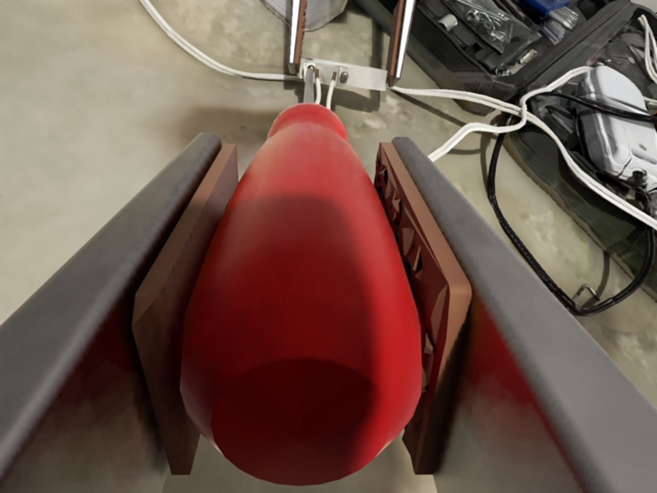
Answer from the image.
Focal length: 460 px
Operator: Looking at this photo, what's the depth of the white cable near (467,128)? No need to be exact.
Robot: 29 cm
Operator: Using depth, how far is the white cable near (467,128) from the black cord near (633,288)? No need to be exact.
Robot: 16 cm
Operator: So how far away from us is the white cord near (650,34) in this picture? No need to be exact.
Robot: 47 cm
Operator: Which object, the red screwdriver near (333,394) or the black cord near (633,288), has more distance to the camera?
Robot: the black cord
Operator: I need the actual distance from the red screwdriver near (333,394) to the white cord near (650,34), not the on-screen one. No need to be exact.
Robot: 59 cm
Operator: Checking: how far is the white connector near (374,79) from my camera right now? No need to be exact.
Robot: 30 cm
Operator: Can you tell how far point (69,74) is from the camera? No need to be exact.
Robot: 27 cm
